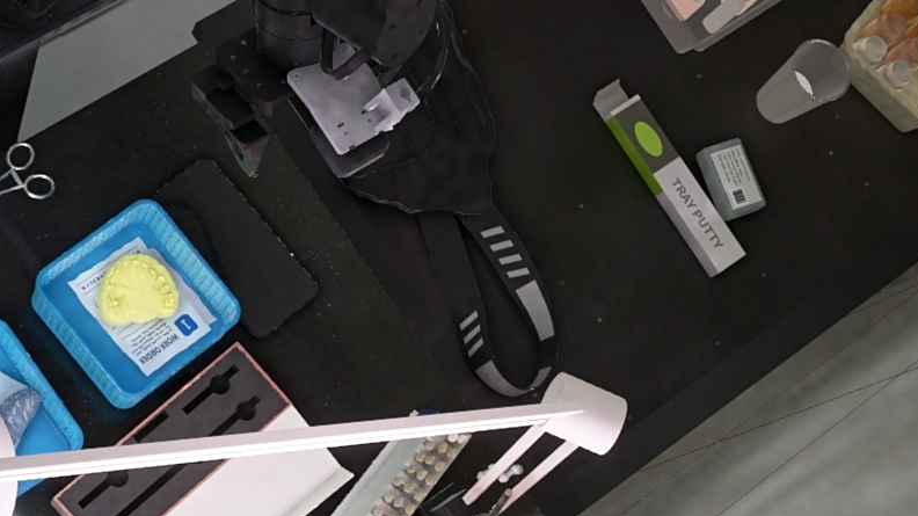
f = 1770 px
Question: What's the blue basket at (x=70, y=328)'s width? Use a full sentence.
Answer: The real-world width of the blue basket at (x=70, y=328) is close to 14 centimeters.

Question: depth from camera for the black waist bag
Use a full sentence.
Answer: The distance from the camera to the black waist bag is 168 centimeters.

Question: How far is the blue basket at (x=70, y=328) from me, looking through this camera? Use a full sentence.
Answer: In camera coordinates, the blue basket at (x=70, y=328) has a depth of 147 centimeters.

